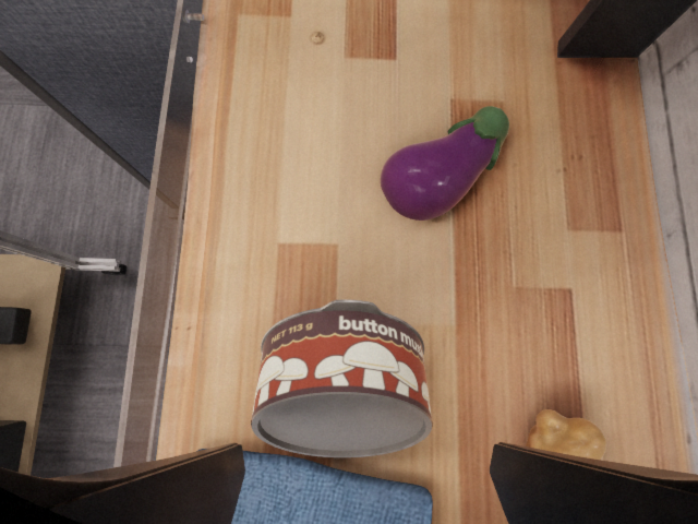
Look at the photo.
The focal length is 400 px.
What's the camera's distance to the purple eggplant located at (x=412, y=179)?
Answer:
Roughly 20 cm from the viewpoint.
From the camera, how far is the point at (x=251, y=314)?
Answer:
Its depth is about 20 cm.
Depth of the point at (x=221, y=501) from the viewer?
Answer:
The depth is 10 cm.
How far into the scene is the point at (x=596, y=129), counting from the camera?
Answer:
It's 22 cm away.
